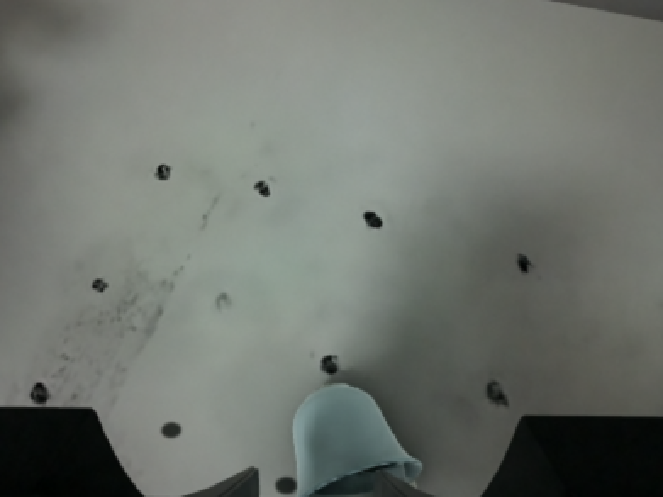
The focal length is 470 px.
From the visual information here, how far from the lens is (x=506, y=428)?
0.731 feet

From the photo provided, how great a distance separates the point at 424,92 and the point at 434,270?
4.69 inches

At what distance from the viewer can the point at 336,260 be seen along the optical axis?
0.853ft

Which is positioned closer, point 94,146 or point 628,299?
point 628,299

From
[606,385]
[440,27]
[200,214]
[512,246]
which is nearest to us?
[606,385]

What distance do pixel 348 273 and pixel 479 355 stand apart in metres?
0.079

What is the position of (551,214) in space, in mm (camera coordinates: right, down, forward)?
(122, -19, 262)

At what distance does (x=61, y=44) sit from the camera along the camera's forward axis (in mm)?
336

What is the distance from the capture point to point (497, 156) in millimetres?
277

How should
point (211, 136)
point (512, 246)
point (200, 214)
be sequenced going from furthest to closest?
point (211, 136) → point (200, 214) → point (512, 246)

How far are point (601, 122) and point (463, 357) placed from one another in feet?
0.542

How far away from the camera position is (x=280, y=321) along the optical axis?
249mm

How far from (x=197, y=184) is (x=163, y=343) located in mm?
97

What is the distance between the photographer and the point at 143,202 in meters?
0.282

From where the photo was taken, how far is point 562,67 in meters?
0.298

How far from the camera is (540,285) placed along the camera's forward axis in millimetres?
247

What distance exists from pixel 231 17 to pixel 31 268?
0.703ft

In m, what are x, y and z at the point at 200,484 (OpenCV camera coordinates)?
(-0.063, 0.113, 0.222)

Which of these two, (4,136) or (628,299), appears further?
(4,136)

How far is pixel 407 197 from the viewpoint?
27.1 cm

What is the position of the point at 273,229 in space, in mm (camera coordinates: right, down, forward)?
(-33, -11, 269)

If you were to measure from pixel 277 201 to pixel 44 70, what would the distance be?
20.3cm

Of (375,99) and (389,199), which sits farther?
(375,99)
